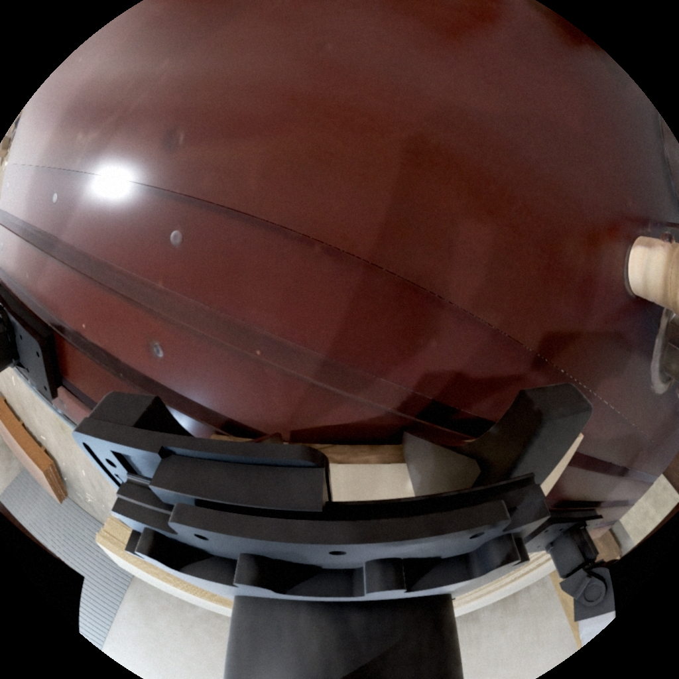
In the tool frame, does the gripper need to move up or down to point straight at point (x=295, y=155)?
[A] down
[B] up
[B]
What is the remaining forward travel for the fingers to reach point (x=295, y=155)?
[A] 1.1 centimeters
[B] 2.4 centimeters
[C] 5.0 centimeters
[B]
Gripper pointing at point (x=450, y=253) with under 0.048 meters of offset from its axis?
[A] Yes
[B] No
[B]
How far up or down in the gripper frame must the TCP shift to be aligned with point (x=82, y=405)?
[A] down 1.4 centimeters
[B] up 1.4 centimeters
[A]
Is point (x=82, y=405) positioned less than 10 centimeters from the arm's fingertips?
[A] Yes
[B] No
[B]
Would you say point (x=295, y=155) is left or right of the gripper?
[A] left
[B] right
[A]
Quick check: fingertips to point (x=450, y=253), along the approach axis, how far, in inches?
0.6 inches
